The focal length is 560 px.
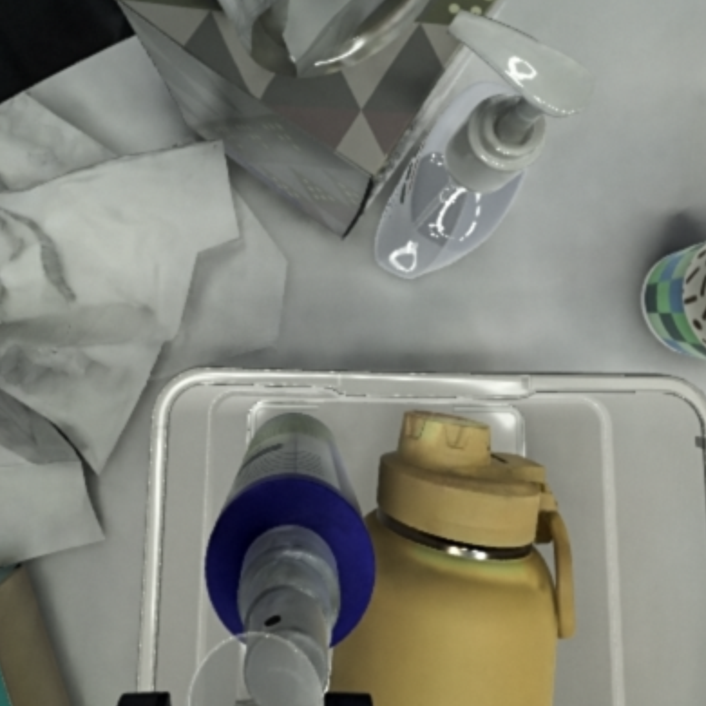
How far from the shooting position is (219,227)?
0.291 meters

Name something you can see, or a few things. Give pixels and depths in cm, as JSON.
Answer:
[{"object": "used tissue", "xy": [87, 268], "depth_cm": 28.2}, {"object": "clear pump bottle", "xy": [448, 216], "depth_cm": 21.2}, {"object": "blue bottle", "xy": [310, 462], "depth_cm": 20.0}]

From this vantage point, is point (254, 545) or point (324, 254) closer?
point (254, 545)

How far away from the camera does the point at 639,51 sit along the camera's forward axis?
0.326m

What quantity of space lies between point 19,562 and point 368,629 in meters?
0.192

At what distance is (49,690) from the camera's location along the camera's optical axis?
29.7 cm

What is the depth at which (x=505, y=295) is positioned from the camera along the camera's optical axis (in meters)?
0.325

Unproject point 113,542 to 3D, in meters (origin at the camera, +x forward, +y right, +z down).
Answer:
(0.309, -0.132, 0.101)

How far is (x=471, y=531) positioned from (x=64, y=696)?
23.5 centimetres

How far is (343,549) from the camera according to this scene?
17.4 centimetres

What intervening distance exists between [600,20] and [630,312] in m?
0.173

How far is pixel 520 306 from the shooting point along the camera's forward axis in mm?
326

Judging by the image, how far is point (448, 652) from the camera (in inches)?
9.13

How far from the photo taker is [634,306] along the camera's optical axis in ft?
1.090

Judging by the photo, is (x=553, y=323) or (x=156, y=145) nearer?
(x=156, y=145)

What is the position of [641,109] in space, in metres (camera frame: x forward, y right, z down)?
(0.328, 0.167, -0.144)

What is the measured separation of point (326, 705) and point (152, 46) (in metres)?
0.218

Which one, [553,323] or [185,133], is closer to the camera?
[185,133]
